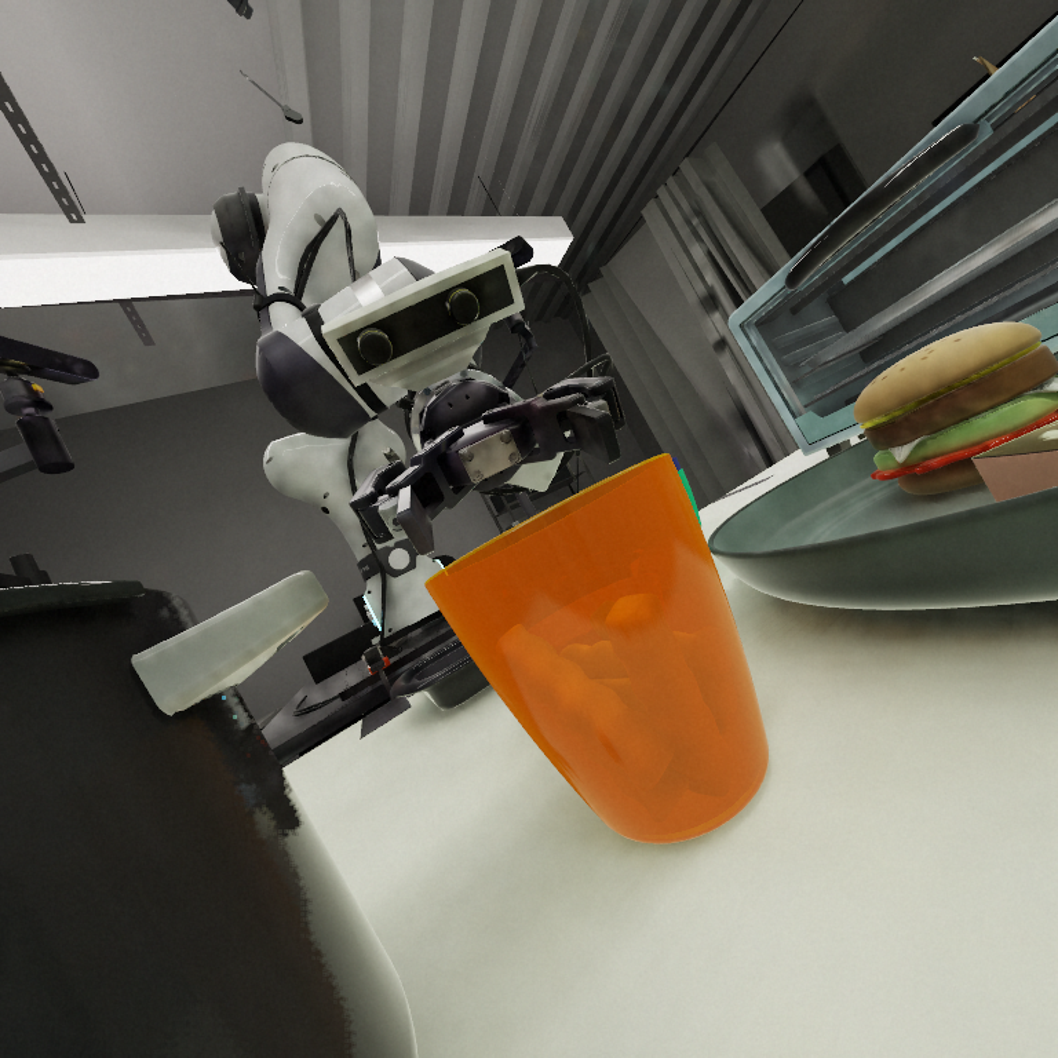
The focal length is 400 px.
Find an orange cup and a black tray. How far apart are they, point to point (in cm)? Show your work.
Orange cup: at (641, 745), depth ≈ 8.5 cm
Black tray: at (434, 677), depth ≈ 28.5 cm
Gap across the image ≈ 10.8 cm
Depth gap = 28.5 - 8.5 = 20.0 cm
Distance = √(gap across the image² + depth gap²) = √(10.8² + 20.0²) = 22.7 cm
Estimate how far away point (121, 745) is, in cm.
3.8
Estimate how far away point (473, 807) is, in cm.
15.4
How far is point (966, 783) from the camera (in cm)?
7.4
